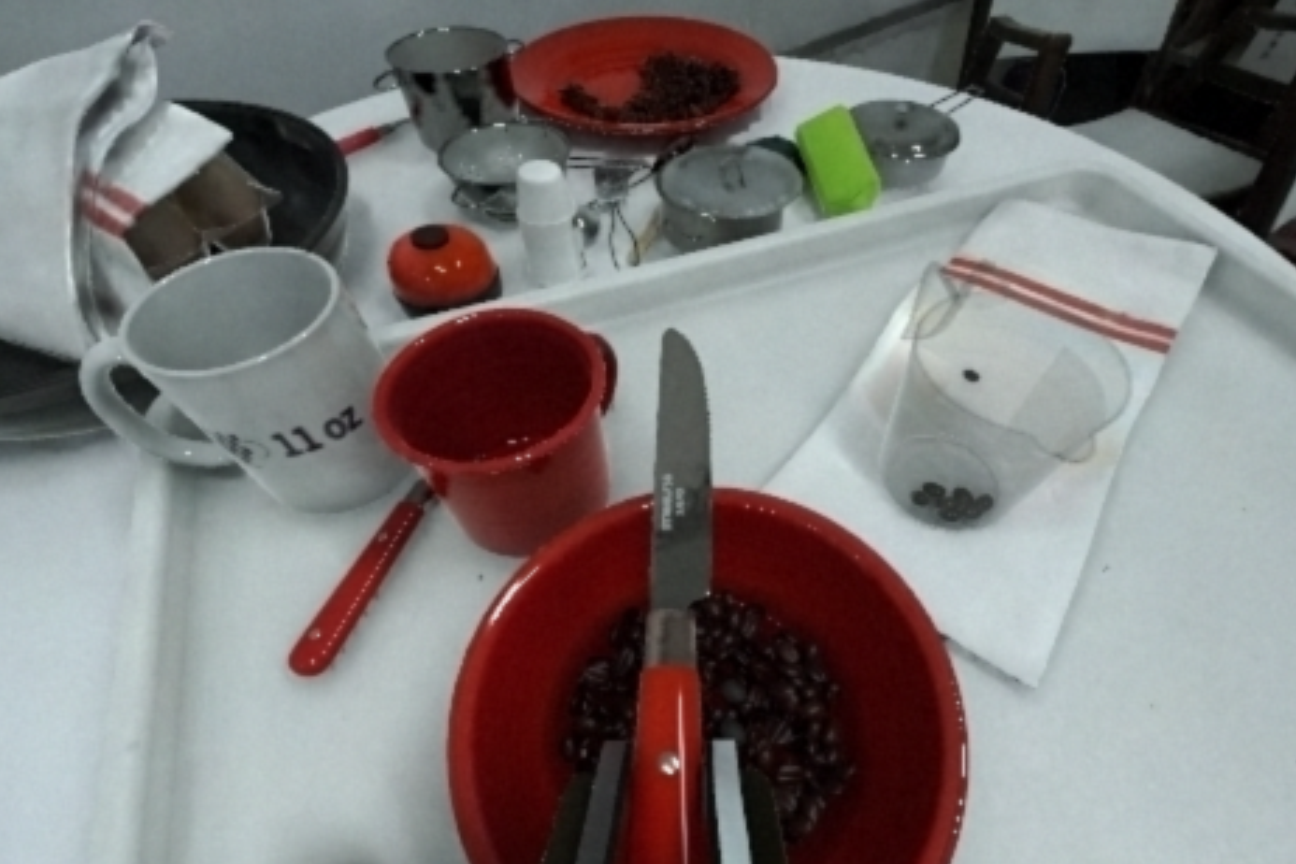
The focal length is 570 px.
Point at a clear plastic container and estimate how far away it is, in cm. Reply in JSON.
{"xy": [983, 427], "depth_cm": 21.0}
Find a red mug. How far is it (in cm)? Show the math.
Position in the image: (551, 394)
Edge pixels: (432, 489), (605, 341)
Size in the image = sqrt((605 - 432)^2 + (489 - 341)^2) = 228 px
Real size: about 10.4 cm
Depth = focal length * real size / size in the image = 570 * 10.4 / 228 = 26.0 cm
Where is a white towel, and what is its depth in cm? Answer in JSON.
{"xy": [21, 225], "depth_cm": 32.3}
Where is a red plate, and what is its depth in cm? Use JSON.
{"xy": [562, 54], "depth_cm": 58.6}
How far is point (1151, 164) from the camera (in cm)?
115.9
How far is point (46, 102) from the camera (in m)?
0.324
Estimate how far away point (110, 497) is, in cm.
29.9
